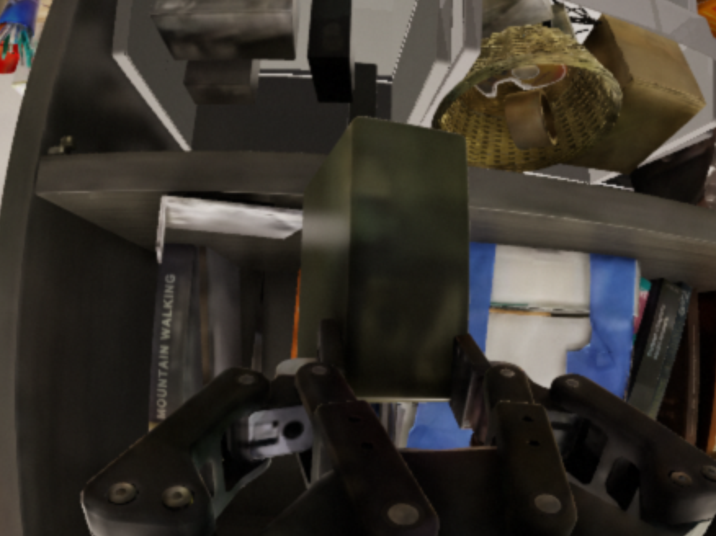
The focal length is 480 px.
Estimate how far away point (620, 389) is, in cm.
34.9
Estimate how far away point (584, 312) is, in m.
0.35
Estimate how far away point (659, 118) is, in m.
0.36
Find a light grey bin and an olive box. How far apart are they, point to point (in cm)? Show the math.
Light grey bin: at (639, 7), depth ≈ 30.5 cm
Olive box: at (396, 285), depth ≈ 14.8 cm
Difference in the image plane ≈ 37.8 cm
Depth difference = 30.5 - 14.8 = 15.7 cm
Total distance = √(difference in the image plane² + depth difference²) = √(37.8² + 15.7²) = 40.9 cm
